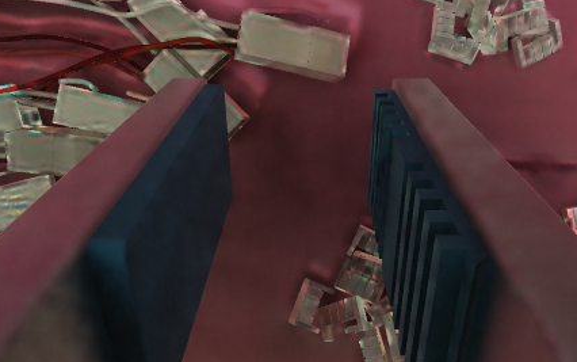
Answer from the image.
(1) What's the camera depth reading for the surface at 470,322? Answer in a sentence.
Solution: It's roughly 1.5 inches from the lens.
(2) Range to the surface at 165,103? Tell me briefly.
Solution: Roughly 2.6 inches from the viewpoint.
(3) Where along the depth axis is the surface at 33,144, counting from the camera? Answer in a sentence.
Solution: The depth is 4.6 inches.
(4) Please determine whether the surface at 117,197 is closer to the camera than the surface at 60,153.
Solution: Yes
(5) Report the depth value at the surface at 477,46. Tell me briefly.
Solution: 4.5 inches from the camera.
